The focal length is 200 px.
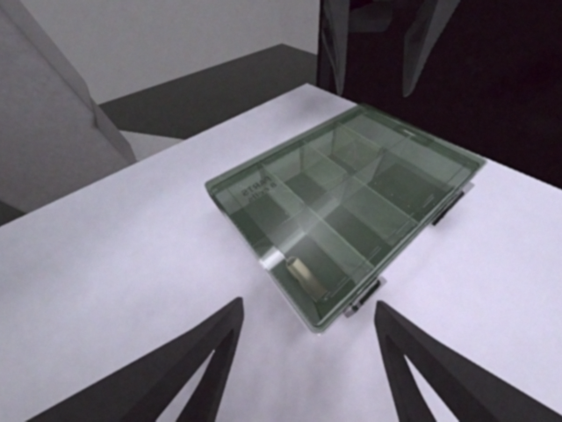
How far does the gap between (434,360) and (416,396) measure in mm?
32

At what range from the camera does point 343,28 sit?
6.80 inches

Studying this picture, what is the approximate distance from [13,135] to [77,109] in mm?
78

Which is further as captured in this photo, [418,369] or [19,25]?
[19,25]

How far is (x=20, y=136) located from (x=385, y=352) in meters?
0.465

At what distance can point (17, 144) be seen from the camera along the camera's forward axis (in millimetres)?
300

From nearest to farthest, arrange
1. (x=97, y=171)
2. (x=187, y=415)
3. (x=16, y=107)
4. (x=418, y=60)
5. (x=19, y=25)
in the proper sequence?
(x=187, y=415) → (x=418, y=60) → (x=19, y=25) → (x=16, y=107) → (x=97, y=171)

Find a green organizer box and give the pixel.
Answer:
(348, 231)

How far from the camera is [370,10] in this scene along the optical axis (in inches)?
7.70

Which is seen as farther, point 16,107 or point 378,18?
point 16,107

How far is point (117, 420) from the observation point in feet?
0.140

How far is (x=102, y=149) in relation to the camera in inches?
13.77

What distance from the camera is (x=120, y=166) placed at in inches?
14.99

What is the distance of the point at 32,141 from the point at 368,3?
45.4cm

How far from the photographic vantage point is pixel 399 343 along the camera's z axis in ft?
0.230

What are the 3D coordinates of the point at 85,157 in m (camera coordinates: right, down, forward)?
(-0.299, -0.085, 0.347)

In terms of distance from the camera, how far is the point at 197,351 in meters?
0.067

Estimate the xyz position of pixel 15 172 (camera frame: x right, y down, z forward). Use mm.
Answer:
(-363, -55, 318)
